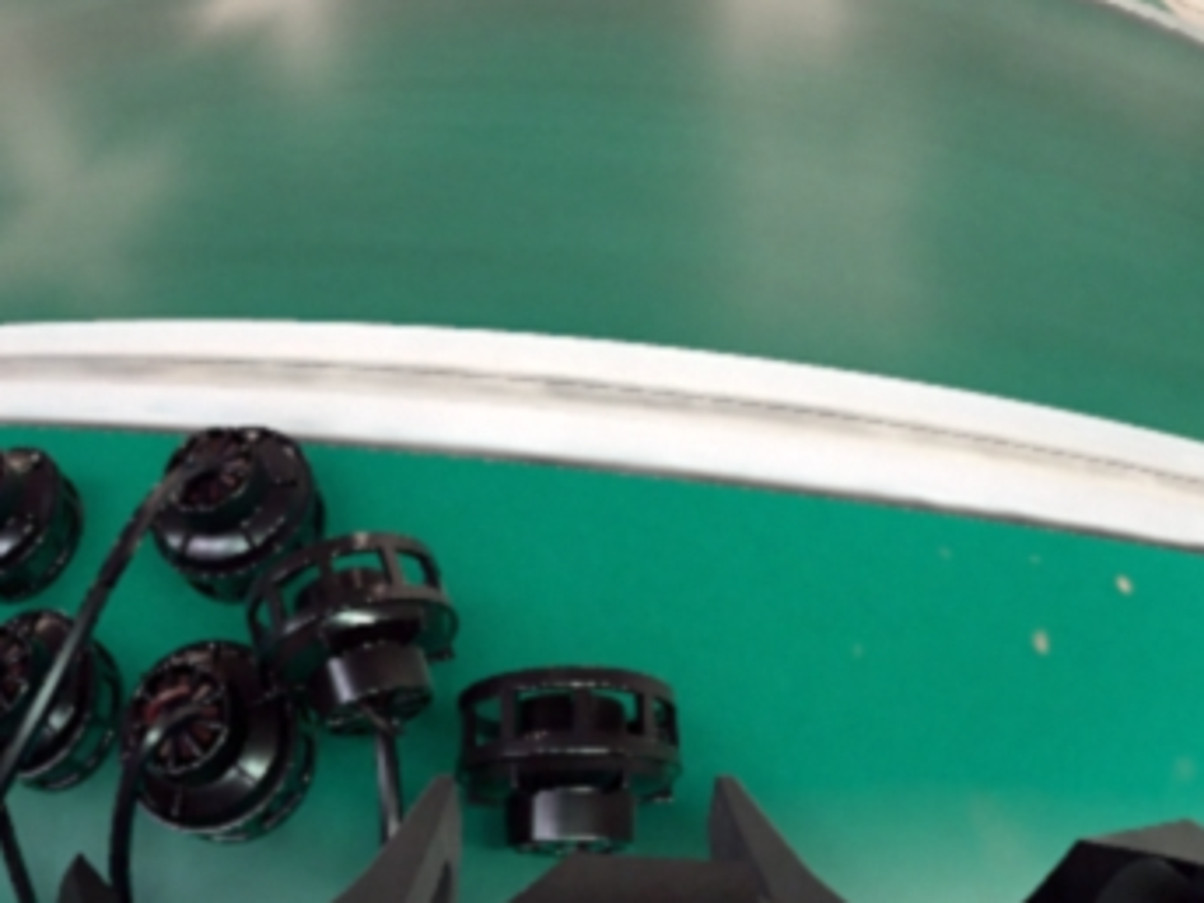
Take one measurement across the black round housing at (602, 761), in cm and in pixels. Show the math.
Physical span ≈ 3.6 cm
Edges: (455, 761), (682, 761)
Span in the image = 682 - 455 = 227 px
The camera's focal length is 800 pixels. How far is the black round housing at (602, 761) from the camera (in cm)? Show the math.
Distance = focal length · physical span / span in the image = 800 · 3.6 / 227 = 12.7 cm
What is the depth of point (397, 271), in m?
0.22
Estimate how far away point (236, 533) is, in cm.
15.5
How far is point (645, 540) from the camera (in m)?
0.17
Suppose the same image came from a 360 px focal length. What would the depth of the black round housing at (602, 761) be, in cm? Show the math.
Distance = focal length · physical span / span in the image = 360 · 3.6 / 227 = 5.7 cm
